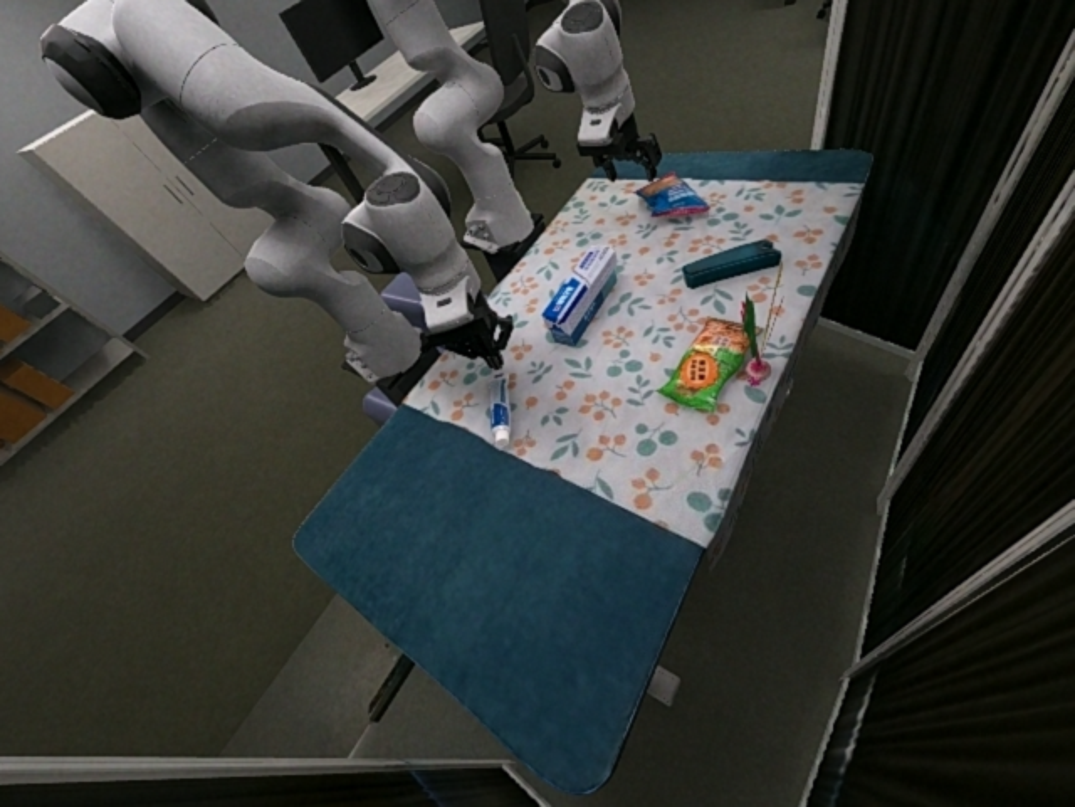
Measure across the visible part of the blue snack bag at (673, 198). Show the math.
Physical size: about 11.2 cm
Endpoints: (652, 216), (689, 186)
Size in the image = sqrt((689 - 652)^2 + (216 - 186)^2) = 48 px
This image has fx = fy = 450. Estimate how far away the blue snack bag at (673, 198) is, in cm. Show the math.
Depth = focal length * physical size / size in the image = 450 * 11.2 / 48 = 105.0 cm
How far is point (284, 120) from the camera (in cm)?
59.1
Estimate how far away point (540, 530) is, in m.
0.736
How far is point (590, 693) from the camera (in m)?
0.581
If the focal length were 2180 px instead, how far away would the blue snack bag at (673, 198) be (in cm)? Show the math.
Depth = focal length * physical size / size in the image = 2180 * 11.2 / 48 = 508.7 cm
